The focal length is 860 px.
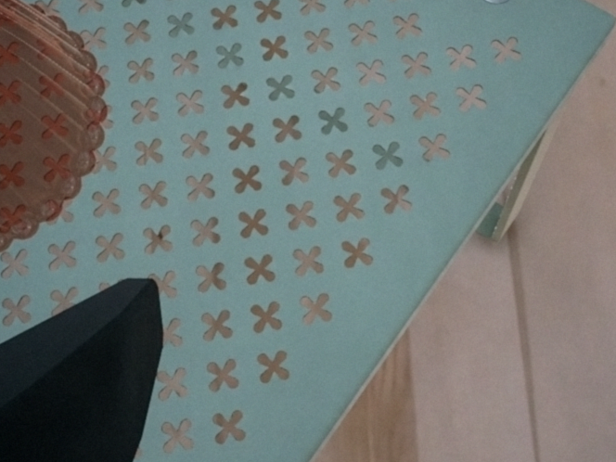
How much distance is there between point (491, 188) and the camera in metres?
0.200

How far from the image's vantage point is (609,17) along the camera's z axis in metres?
0.212

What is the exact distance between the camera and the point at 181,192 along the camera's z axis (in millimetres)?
205

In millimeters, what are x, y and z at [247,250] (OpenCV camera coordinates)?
(-14, 5, 199)

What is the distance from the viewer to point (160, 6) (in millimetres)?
222

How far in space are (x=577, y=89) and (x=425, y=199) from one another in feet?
0.664

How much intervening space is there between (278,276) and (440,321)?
0.162m

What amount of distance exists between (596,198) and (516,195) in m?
0.077

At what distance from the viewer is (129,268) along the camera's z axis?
0.200m

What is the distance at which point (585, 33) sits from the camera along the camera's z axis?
0.211m

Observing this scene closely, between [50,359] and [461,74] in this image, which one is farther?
[461,74]

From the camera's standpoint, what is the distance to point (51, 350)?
0.294ft

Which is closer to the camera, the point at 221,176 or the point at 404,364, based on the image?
the point at 221,176

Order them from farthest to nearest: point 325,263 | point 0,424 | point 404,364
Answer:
1. point 404,364
2. point 325,263
3. point 0,424

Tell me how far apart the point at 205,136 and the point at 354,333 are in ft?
0.672

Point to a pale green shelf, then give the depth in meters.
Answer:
(336, 358), 0.190 meters

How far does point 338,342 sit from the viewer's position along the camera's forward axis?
0.191m

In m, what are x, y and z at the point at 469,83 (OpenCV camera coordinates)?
(0.040, -0.036, 0.209)
